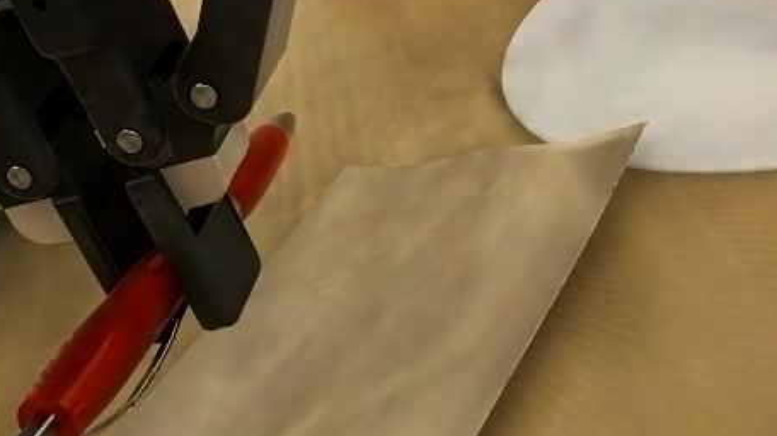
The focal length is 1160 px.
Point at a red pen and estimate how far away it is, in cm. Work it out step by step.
Pixel: (149, 310)
Endpoints: (63, 344), (132, 405)
Size in the image = √((132 − 63)² + (405 − 344)²) = 92 px
Actual size ≈ 1.6 cm
Distance = focal length × actual size / size in the image = 1160 × 1.6 / 92 = 20.2 cm
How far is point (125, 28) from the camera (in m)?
0.207
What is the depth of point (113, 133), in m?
0.210
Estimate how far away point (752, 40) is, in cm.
28.7
